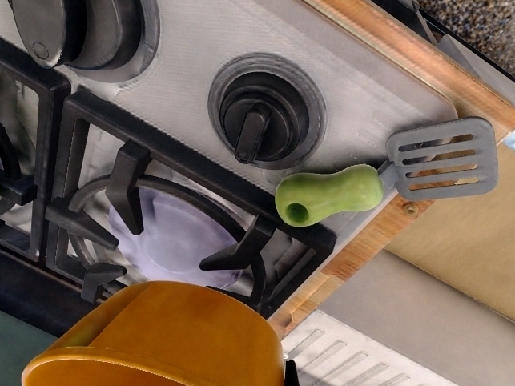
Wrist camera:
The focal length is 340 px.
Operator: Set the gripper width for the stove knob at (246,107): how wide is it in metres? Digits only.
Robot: 0.033
